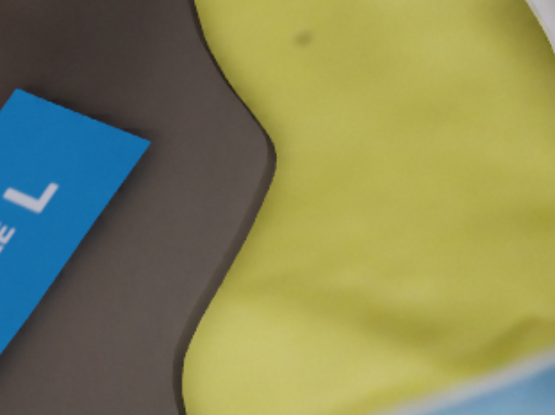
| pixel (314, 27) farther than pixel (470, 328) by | 5.2 cm |
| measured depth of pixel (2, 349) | 32.4 cm |
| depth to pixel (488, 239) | 31.3 cm |
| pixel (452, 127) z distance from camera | 32.7 cm |
